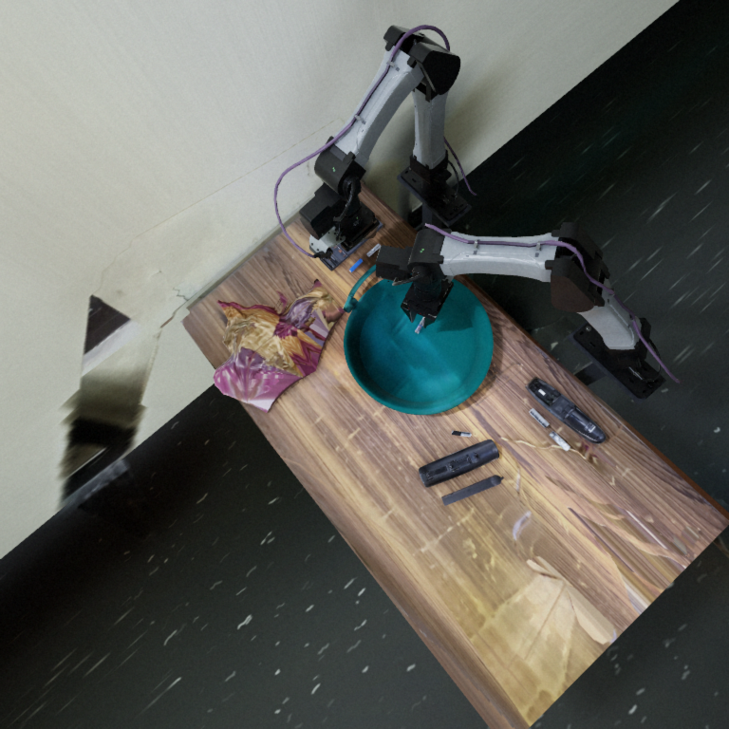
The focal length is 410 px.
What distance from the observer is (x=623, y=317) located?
0.742 m

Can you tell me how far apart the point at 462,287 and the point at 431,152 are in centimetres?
30.8

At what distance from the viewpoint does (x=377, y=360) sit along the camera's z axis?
1029 mm

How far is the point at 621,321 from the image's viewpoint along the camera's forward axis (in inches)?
29.21

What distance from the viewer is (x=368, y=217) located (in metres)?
0.924

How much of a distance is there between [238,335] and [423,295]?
19.29 inches

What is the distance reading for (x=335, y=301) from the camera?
3.564 feet

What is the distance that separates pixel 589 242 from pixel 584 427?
44.8cm

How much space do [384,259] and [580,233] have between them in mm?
331

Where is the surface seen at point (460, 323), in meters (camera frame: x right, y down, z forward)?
(0.237, -0.102, 1.018)

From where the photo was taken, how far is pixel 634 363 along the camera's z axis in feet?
2.705

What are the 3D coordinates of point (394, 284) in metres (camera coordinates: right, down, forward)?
(0.054, -0.145, 0.748)

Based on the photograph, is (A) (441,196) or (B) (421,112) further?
(A) (441,196)

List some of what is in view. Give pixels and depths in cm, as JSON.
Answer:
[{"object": "long remote back cover", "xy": [462, 494], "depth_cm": 93.0}, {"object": "patterned cloth", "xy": [271, 339], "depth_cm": 104.3}, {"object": "black remote", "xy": [452, 464], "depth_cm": 94.2}]

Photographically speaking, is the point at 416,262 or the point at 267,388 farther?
the point at 267,388

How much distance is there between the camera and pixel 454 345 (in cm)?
100.9

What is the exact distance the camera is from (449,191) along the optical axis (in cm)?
109.8

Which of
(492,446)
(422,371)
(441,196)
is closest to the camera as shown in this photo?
(492,446)
